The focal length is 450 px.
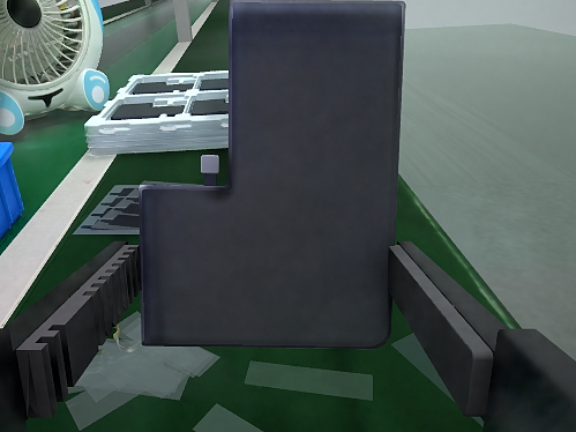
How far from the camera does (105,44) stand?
1420 mm

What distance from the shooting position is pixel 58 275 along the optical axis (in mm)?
312

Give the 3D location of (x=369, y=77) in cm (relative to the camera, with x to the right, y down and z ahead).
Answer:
(2.0, -3.4, 11.5)

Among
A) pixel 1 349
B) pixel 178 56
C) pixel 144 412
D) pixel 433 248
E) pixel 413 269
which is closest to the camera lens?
pixel 1 349

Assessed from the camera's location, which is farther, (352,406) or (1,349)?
(352,406)

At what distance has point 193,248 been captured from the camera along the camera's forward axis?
4.63 inches

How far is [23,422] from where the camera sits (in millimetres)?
68

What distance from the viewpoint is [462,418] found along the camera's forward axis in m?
0.20

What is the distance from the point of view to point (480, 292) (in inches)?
11.24

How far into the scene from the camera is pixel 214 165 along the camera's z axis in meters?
0.12

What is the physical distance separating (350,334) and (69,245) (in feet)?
0.97

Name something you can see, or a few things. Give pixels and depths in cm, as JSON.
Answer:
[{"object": "white tray", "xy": [103, 123], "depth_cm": 51.6}]

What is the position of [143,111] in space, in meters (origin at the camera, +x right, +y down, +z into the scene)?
(-0.184, -0.133, 0.580)

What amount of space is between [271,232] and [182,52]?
1.19m

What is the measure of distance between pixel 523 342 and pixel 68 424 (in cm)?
21.1

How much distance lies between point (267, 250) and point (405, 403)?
0.14m

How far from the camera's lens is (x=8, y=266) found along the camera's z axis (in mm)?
324

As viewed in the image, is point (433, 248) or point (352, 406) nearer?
point (352, 406)
